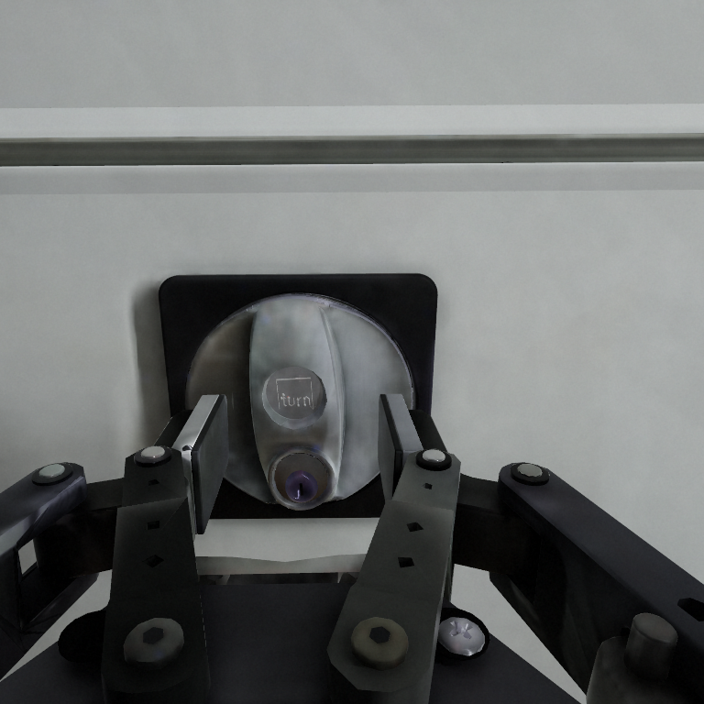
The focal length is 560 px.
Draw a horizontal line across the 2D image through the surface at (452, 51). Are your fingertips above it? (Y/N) N
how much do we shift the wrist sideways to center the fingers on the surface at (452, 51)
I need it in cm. 4 to the right
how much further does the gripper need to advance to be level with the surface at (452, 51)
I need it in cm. 2
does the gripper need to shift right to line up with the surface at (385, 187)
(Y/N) Y
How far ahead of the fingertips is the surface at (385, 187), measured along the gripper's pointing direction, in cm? 2
